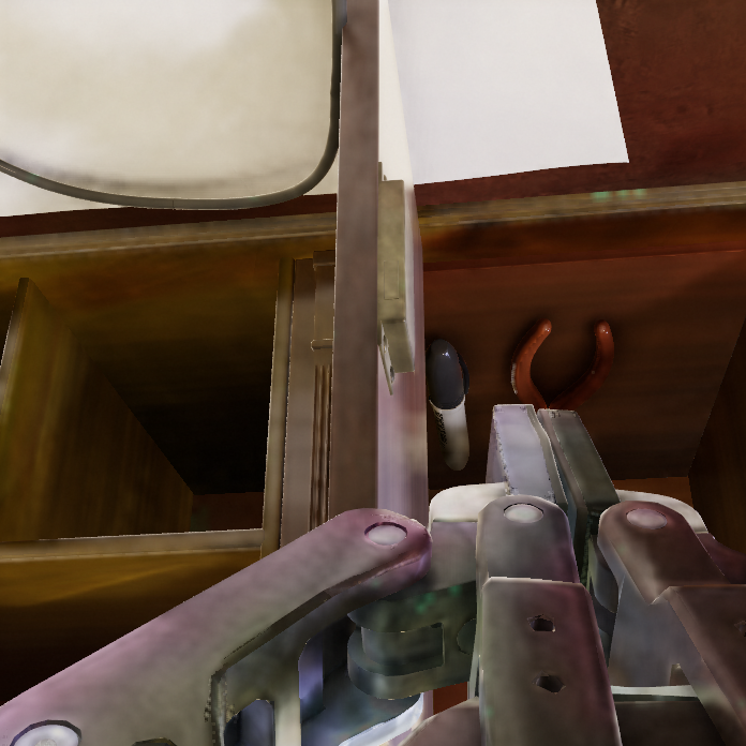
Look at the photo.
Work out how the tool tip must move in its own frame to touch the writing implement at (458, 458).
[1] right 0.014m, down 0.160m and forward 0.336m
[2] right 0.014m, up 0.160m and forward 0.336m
1

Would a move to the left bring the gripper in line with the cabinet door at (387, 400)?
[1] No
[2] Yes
2

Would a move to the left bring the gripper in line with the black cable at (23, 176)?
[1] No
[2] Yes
2

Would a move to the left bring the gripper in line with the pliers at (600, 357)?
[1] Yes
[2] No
2

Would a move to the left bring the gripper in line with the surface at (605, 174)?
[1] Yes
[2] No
2

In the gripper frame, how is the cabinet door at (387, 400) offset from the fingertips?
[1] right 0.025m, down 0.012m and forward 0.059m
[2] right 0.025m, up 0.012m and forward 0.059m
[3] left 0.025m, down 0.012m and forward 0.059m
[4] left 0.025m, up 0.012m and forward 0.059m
3

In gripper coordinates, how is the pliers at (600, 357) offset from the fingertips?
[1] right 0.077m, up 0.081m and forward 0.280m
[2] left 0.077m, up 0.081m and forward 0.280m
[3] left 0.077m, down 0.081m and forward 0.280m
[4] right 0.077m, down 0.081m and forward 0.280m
4

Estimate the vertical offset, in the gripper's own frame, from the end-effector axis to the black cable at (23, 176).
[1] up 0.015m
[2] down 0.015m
1

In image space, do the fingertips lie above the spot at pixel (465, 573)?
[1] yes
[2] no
1

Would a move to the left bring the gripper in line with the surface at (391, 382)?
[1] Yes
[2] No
1

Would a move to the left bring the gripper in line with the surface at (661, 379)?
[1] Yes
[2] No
2

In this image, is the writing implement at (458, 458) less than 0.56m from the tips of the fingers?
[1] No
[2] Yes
2

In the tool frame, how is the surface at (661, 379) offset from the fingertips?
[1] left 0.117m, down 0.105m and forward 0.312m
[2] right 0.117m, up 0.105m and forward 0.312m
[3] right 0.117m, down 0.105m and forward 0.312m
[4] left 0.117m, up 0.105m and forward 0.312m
3

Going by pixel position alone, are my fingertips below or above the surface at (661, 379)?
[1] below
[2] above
1

